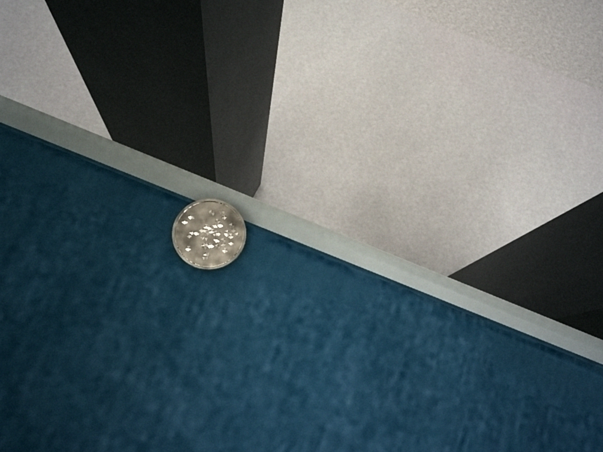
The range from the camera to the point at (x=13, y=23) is 1.040 metres.
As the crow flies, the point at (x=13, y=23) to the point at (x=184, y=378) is 1.064 metres.
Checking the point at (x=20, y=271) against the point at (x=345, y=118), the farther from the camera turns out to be the point at (x=345, y=118).
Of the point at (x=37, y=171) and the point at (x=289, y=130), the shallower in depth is the point at (x=37, y=171).
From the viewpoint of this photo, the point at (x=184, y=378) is 0.190 metres away.
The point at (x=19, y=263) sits 0.194 metres from the camera.
